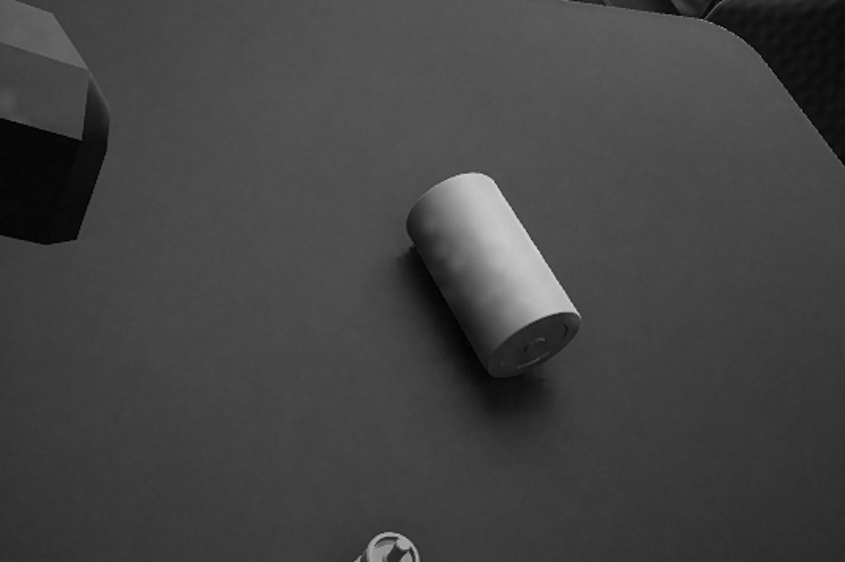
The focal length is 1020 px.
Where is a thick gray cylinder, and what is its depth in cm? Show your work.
Pixel: (477, 283)
Edges: (433, 186), (544, 361)
Apparent size = √((544 - 433)² + (361 - 186)²) = 207 px
Actual size ≈ 6.5 cm
Distance = focal length · actual size / apparent size = 1020 · 6.5 / 207 = 32.0 cm
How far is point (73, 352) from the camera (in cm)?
26.2
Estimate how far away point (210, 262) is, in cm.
30.0
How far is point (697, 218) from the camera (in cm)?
42.0
